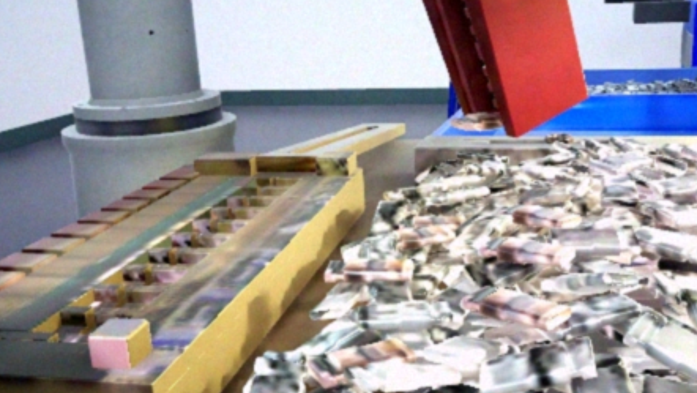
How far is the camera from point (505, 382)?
11.7 cm

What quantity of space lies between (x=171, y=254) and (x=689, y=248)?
0.11 m

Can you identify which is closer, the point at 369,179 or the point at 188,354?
the point at 188,354

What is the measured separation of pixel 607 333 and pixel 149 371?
3.19 inches

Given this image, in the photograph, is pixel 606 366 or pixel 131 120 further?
pixel 131 120

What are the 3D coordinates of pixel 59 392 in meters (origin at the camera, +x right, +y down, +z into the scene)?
(-0.045, 0.031, 0.127)

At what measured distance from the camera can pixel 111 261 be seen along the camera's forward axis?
18.0cm

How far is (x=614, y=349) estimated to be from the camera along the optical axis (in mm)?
136

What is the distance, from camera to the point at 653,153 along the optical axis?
8.87 inches

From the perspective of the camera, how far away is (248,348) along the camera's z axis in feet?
0.53

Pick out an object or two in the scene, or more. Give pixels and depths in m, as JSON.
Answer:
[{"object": "slotted tray", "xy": [193, 302], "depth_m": 0.154}]

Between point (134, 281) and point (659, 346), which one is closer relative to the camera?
point (659, 346)

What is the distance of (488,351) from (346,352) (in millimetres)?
24

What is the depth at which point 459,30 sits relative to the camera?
187mm

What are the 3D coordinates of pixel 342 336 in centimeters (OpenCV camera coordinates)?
(-0.1, 2.7, 15.1)

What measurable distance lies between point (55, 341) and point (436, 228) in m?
0.09

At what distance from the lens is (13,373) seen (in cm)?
12.9

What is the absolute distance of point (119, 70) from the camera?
2.337ft
